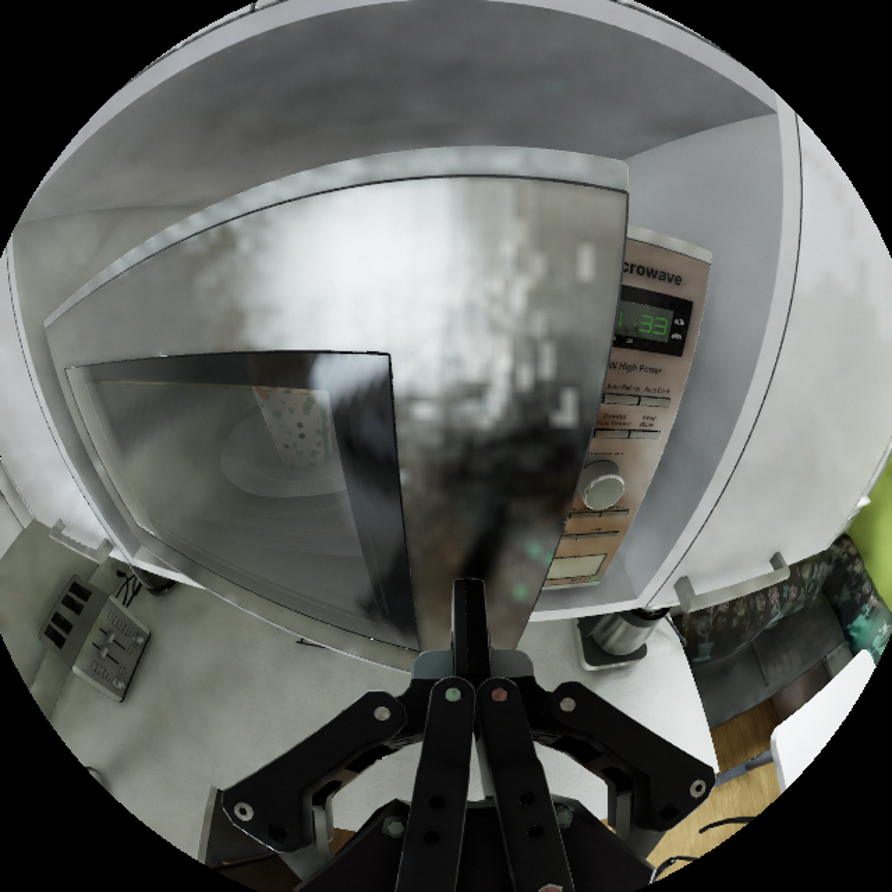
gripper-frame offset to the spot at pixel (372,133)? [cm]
7.4 centimetres to the left, then 25.0 centimetres up, then 24.7 centimetres forward
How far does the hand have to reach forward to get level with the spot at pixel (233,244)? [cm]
1.2 centimetres
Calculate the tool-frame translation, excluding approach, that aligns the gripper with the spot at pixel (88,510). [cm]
41.3 centimetres to the left, then 6.8 centimetres down
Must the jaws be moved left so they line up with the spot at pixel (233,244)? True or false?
true
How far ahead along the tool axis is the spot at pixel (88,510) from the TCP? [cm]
7.8 centimetres
